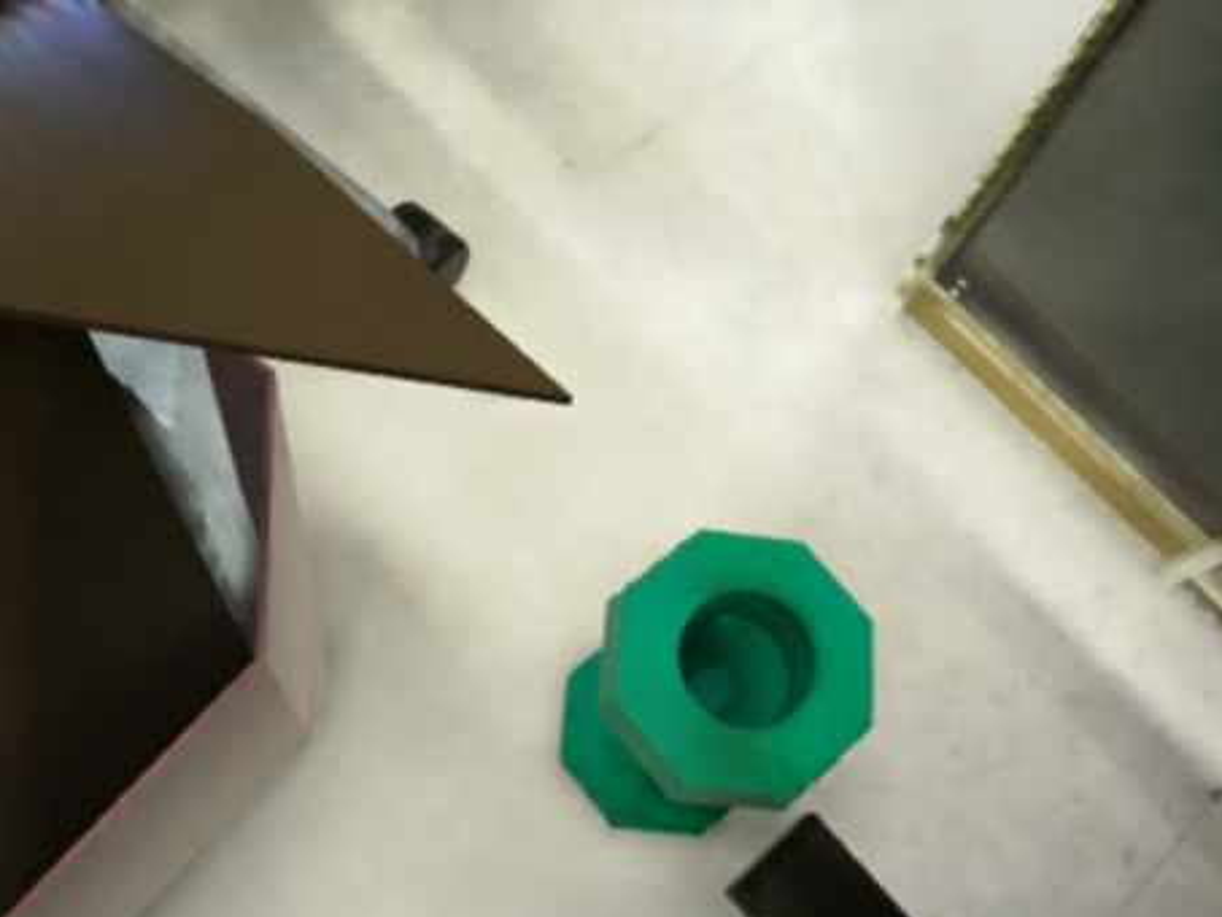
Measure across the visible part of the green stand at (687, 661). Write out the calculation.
Actual span ≈ 12.3 cm
Opposite edges: (622, 588), (803, 792)
Span in the image = √((803 - 622)² + (792 - 588)²) = 273 px
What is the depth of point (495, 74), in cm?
89.0
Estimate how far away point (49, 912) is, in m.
0.46
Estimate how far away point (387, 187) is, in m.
0.84
